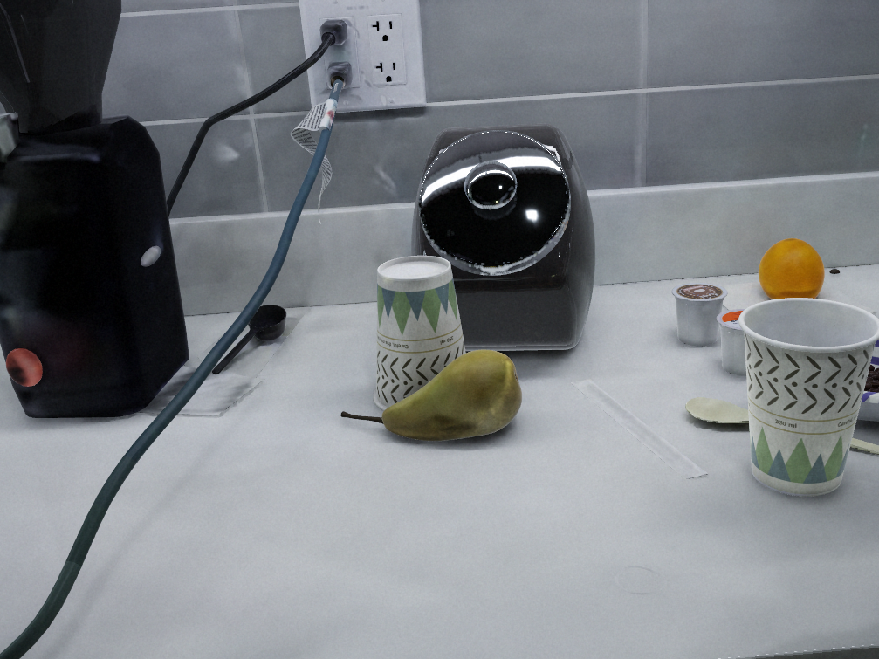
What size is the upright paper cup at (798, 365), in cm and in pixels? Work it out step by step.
Real span ~ 13.4 cm
Endpoints: (765, 486), (818, 298)
Span in the image = sqrt((818 - 765)**2 + (486 - 298)**2) = 195 px
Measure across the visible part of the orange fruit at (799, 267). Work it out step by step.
Real span ~ 6.2 cm
Endpoints: (758, 269), (823, 267)
Span in the image = sqrt((823 - 758)**2 + (269 - 267)**2) = 65 px
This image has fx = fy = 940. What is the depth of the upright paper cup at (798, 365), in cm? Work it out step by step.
Depth = focal length * real span / span in the image = 940 * 13.4 / 195 = 64.6 cm
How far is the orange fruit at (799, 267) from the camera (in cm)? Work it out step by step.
Depth = focal length * real span / span in the image = 940 * 6.2 / 65 = 89.7 cm
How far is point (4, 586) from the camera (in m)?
0.585
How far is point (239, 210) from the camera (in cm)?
99.1
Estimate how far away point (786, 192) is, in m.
1.004
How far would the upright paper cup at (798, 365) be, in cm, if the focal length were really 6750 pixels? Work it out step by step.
Depth = focal length * real span / span in the image = 6750 * 13.4 / 195 = 463.8 cm
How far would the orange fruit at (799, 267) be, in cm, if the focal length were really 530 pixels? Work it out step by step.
Depth = focal length * real span / span in the image = 530 * 6.2 / 65 = 50.6 cm
